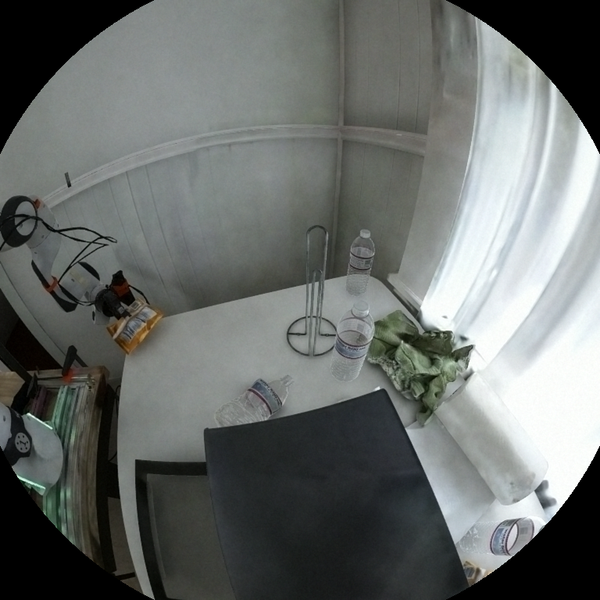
Let me know the depth of the clear water bottle located at (x=350, y=349). (in inches)
Answer: 14.6 inches.
Given the spot at (x=437, y=359) and the orange snack bag located at (x=133, y=328), return the one farther from the camera.
Answer: The orange snack bag located at (x=133, y=328).
Is the spot at (x=350, y=119) at less than 60 inches from the camera?
Answer: Yes.
Can you tell if the metal stand located at (x=316, y=331) is closer to the camera than the spot at (x=335, y=296)?
Answer: Yes.
So how far away from us is the green cloth located at (x=430, y=366) in this picture? (in inches)
Answer: 16.3 inches.
If I'm looking through this camera, how far away is the spot at (x=168, y=380)? (in inches)
Answer: 17.6 inches.
